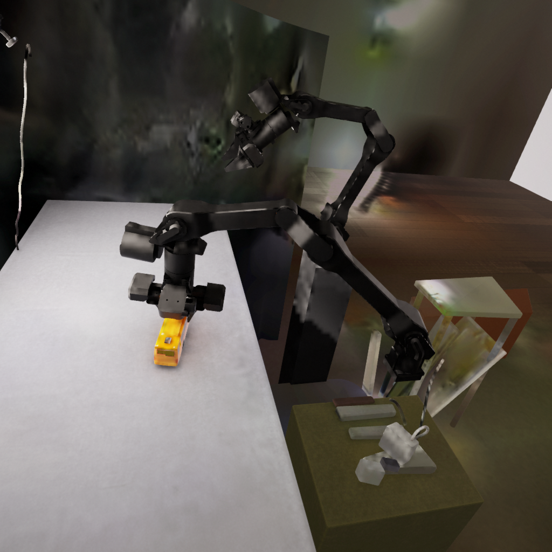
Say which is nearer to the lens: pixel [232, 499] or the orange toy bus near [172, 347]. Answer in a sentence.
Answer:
Pixel [232, 499] is closest.
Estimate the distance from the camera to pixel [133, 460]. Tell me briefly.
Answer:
Roughly 598 mm.
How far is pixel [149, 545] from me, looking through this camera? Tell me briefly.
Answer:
Close to 505 mm.
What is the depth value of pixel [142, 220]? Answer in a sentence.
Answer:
I'd say 1295 mm.
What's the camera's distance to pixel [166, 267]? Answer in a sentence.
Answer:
I'd say 721 mm.
